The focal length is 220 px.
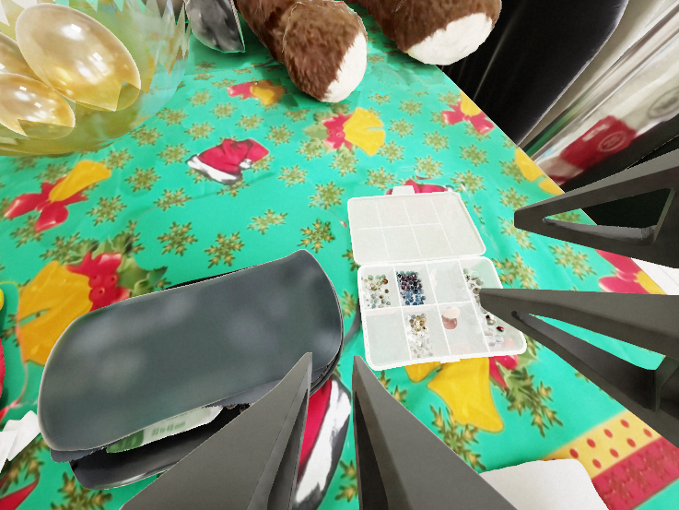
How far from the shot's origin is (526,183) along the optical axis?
0.305 metres

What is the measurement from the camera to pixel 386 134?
343mm

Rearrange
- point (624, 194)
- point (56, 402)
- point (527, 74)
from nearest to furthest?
point (624, 194)
point (56, 402)
point (527, 74)

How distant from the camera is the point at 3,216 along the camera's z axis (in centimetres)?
25.9

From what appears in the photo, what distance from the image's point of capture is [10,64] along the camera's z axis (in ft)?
0.887

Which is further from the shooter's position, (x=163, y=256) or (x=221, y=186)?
(x=221, y=186)

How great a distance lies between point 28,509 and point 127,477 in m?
0.092

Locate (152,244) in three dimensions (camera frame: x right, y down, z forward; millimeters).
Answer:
(-217, -13, 248)

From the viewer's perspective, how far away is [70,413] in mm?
139

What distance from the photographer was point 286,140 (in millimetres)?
331

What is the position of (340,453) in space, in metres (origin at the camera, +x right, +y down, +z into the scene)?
(0.000, 0.153, 0.173)

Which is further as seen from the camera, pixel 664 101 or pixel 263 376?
pixel 664 101

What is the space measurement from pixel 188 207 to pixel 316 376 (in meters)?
0.257

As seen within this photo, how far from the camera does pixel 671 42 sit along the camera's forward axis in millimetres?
286

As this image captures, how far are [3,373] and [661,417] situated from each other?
424 millimetres

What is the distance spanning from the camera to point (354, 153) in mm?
322

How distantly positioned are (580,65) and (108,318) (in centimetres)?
80.2
